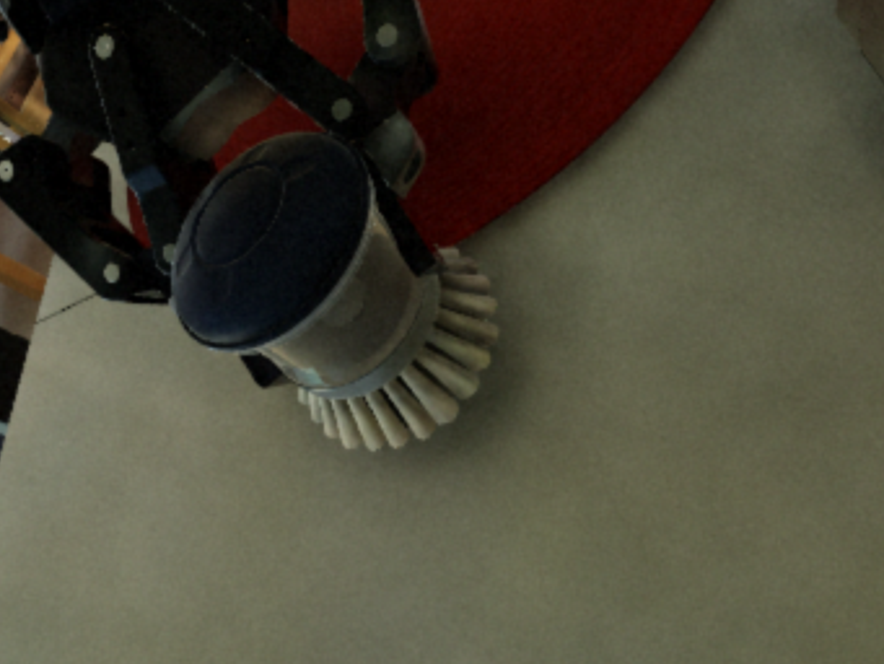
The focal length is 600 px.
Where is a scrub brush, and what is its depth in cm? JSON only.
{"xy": [252, 260], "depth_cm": 12.6}
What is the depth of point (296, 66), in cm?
15.0
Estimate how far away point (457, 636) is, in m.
0.172
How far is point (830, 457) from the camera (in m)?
0.142
